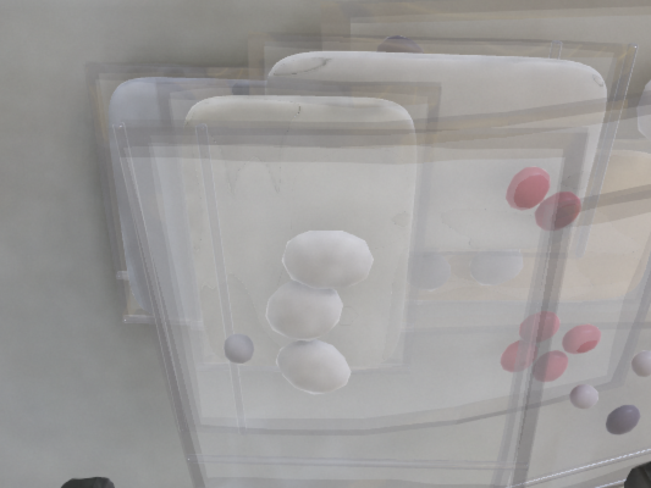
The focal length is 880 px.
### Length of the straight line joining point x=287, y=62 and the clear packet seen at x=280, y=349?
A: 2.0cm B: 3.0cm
B

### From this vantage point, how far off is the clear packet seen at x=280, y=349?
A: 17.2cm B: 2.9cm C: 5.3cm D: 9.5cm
D

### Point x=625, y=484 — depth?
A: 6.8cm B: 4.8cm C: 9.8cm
C

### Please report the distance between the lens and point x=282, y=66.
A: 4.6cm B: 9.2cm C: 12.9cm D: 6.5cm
B

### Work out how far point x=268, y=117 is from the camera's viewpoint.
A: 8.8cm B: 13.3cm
A

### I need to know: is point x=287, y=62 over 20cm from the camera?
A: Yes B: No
B

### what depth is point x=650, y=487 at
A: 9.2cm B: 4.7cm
A

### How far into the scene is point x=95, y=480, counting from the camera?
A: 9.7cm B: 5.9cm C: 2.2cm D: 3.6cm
A

